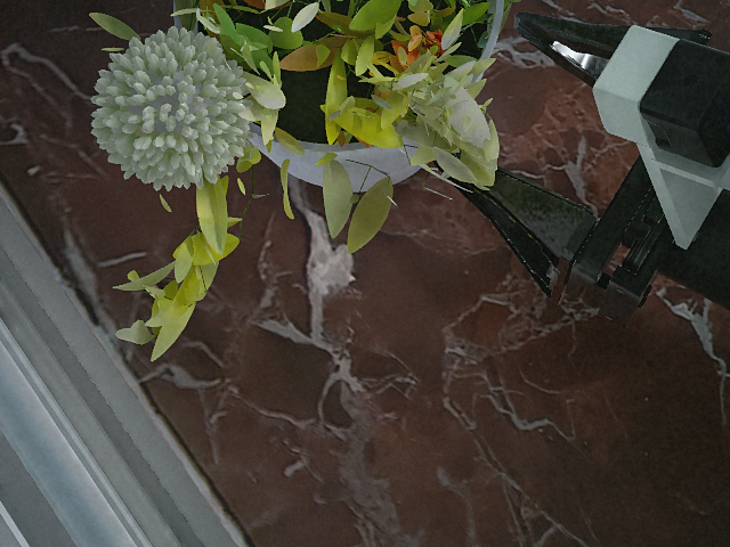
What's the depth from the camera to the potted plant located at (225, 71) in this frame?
about 650 millimetres

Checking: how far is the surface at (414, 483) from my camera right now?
about 762 millimetres

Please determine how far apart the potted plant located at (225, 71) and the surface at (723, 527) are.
about 292 millimetres

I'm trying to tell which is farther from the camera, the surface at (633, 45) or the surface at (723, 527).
the surface at (723, 527)

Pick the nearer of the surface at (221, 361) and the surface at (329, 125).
the surface at (329, 125)

